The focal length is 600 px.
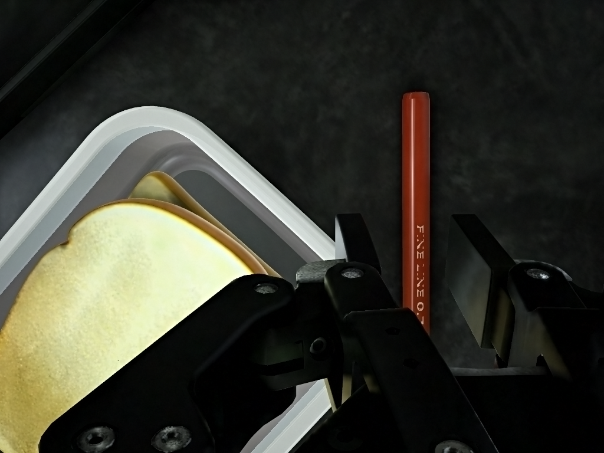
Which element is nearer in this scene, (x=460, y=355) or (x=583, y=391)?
(x=583, y=391)

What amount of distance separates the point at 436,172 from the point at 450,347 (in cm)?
8.1

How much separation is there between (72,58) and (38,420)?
15.8 cm

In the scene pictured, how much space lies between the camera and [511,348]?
0.124 metres

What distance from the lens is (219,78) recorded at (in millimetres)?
279

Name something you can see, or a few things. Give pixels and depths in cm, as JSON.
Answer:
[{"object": "red pen", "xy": [413, 150], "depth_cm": 26.2}]

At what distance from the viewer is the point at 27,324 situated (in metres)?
0.251

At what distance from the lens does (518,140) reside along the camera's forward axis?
0.882ft

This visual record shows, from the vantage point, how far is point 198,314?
0.111m

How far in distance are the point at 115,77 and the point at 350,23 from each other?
0.112m

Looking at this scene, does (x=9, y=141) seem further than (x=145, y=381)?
Yes

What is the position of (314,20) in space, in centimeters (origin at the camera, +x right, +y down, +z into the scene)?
(0.5, -9.3, 27.3)

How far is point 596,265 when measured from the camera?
27.0 centimetres

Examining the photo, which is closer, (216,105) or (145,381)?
(145,381)

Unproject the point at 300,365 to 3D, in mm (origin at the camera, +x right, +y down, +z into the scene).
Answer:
(0, 29, 125)

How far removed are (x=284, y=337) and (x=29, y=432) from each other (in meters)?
0.188

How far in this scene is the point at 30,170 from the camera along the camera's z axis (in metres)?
0.290

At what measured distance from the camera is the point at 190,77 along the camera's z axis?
0.280 m
